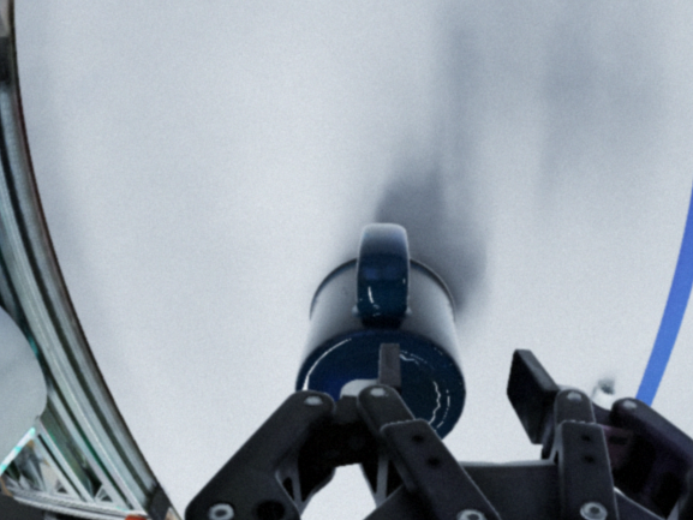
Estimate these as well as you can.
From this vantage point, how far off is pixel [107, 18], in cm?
23.4 cm.
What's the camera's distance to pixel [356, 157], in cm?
26.1 cm.
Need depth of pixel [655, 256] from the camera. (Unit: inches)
10.2 in.
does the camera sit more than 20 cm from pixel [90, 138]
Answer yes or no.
Yes.
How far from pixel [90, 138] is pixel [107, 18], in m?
0.087 m.
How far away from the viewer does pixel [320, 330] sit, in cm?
22.2 cm.
